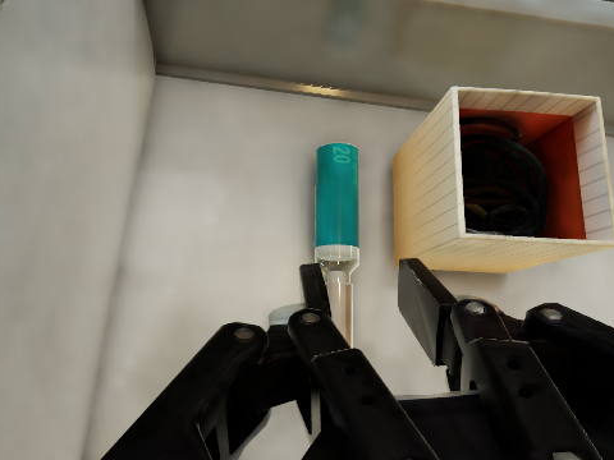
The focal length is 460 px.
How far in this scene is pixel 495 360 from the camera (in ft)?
0.327

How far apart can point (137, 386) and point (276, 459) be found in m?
0.078

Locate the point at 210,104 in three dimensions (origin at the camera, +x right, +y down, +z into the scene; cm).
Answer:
(-5.6, -7.3, 26.0)

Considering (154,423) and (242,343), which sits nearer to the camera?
(154,423)

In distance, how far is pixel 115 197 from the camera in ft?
0.704

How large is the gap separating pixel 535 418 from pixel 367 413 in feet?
0.098

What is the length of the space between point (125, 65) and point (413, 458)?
0.201 m

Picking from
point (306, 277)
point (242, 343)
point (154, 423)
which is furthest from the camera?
point (306, 277)

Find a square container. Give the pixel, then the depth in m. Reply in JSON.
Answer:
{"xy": [589, 210], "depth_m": 0.199}

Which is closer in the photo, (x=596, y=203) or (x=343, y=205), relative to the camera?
(x=596, y=203)

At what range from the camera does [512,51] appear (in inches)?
9.38

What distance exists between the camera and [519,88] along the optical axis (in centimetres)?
26.2

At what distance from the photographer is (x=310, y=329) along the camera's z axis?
4.72 inches

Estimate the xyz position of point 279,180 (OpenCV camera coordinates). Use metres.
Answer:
(-0.016, -0.028, 0.255)

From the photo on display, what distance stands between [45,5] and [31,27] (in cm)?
1.1

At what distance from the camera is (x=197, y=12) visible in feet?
0.736

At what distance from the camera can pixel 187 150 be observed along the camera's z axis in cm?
25.2

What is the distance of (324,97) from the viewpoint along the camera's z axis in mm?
270
